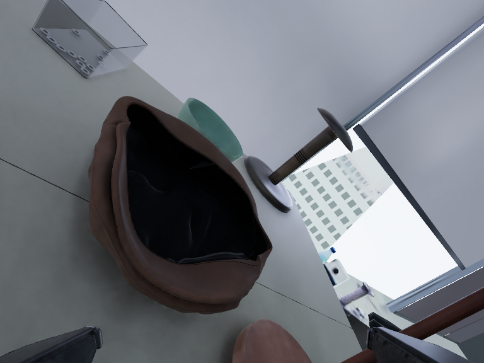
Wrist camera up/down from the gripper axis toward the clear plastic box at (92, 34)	up
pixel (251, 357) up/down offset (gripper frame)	5.8 inches down
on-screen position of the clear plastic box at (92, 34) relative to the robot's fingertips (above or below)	above
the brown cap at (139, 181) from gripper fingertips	10.5 inches
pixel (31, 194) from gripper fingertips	9.4 inches
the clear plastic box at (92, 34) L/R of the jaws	left
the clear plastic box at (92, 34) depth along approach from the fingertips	13.5 inches
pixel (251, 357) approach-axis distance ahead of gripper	6.7 inches
